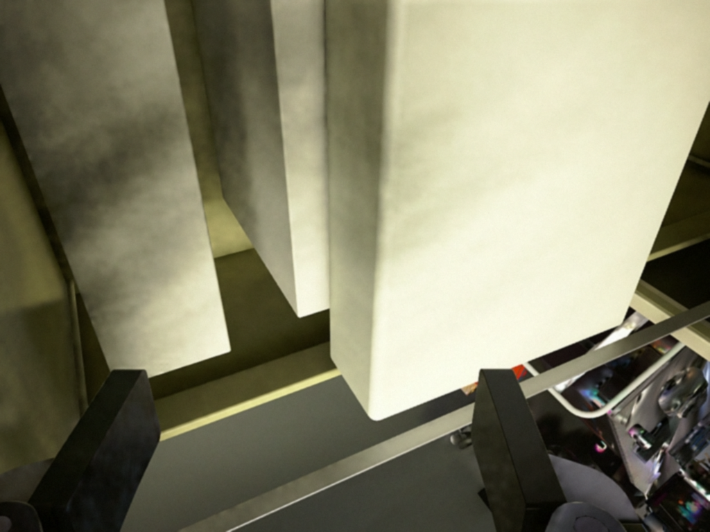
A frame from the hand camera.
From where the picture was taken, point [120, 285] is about 0.253 m away.
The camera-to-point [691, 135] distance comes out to 0.293 m.
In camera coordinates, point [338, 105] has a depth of 0.238 m.
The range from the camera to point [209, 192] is 0.433 m.
